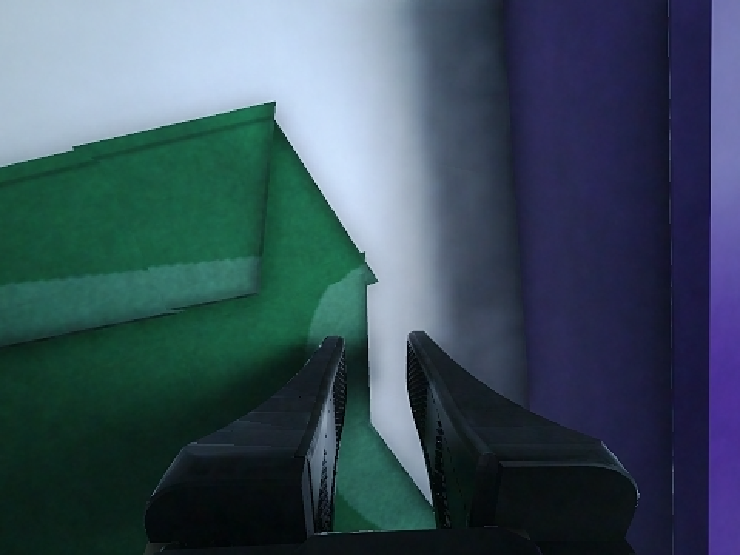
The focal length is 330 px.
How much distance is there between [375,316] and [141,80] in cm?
12.1

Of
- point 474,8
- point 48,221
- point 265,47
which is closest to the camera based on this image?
point 48,221

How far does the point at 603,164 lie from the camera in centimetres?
11.3

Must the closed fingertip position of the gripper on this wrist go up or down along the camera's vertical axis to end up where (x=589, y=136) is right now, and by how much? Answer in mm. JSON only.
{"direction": "up", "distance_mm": 77}

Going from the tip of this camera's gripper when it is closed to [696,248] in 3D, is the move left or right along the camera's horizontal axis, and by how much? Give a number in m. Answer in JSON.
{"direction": "right", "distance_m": 0.075}

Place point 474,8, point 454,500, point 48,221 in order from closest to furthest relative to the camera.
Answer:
1. point 454,500
2. point 48,221
3. point 474,8

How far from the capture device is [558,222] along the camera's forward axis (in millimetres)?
133

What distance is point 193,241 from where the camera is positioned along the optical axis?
111 millimetres

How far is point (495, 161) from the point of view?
15.0 centimetres

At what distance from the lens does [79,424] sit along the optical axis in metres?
0.110

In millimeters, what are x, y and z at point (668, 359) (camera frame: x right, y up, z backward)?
(90, -25, -103)

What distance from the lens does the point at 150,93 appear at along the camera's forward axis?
11.1 cm

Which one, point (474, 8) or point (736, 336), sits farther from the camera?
point (474, 8)

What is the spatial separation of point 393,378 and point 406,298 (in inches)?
1.43

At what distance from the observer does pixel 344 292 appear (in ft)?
0.431

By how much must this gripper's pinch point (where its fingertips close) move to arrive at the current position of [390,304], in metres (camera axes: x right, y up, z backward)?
(0.007, 0.017, -0.022)

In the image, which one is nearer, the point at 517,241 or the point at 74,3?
the point at 74,3

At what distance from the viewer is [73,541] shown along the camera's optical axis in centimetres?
11.3

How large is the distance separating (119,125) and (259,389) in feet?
0.348

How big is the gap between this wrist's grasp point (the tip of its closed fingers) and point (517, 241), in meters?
0.089

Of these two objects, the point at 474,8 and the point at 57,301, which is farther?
the point at 474,8

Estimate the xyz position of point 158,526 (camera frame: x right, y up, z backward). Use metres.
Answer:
(-0.032, -0.037, -0.048)

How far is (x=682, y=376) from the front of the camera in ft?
0.287

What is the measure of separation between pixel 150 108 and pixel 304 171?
0.185ft

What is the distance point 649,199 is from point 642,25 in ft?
0.160

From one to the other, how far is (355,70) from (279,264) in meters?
0.082

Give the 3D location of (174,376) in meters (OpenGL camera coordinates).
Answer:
(-0.072, -0.036, -0.117)
